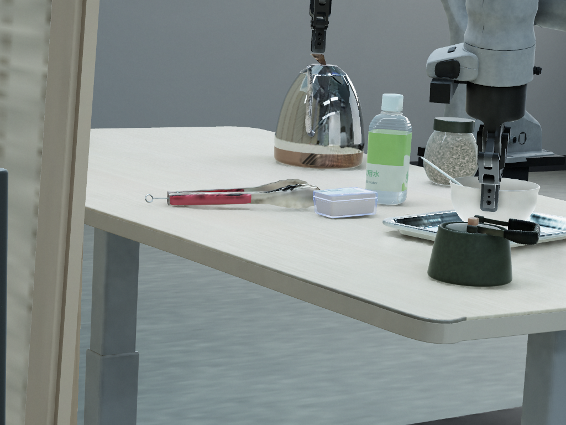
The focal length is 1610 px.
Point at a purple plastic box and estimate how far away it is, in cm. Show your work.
Location: (332, 205)
Edge pixels: (314, 205), (378, 199)
Size in the image = √((378 - 314)² + (205 - 199)²) = 64 px
Actual size ≈ 8.9 cm
Distance from the camera = focal length × actual size / size in the image = 1610 × 8.9 / 64 = 223.9 cm
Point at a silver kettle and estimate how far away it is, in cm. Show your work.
Location: (306, 112)
Edge pixels: (316, 168), (327, 75)
Size in the image = √((327 - 316)² + (168 - 75)²) = 94 px
Actual size ≈ 15.4 cm
Distance from the camera = focal length × actual size / size in the image = 1610 × 15.4 / 94 = 263.8 cm
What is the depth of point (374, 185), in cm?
232.5
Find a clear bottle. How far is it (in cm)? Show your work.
Location: (384, 126)
Edge pixels: (385, 204), (391, 111)
Size in the image = √((391 - 385)² + (204 - 111)²) = 93 px
Actual size ≈ 13.4 cm
Distance from the camera = focal length × actual size / size in the image = 1610 × 13.4 / 93 = 232.0 cm
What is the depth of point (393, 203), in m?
2.325
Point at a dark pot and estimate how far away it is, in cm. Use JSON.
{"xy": [483, 269], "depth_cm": 178.1}
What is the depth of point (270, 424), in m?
3.693
